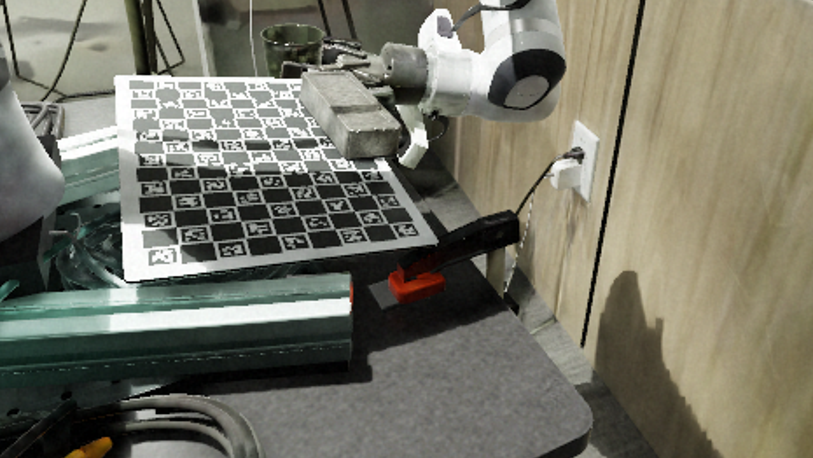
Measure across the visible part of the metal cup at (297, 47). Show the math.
True span: about 6.6 cm
Edges: (264, 54), (323, 43)
Apparent span = sqrt((323 - 264)^2 + (54 - 43)^2) = 60 px
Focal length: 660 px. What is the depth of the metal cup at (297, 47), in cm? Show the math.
Depth = focal length * true span / apparent span = 660 * 6.6 / 60 = 72.6 cm
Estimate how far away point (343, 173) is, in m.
0.54
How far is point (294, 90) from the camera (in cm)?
66.7
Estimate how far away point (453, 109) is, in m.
0.84
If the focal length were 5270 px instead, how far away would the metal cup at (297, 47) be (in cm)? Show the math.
Depth = focal length * true span / apparent span = 5270 * 6.6 / 60 = 579.7 cm
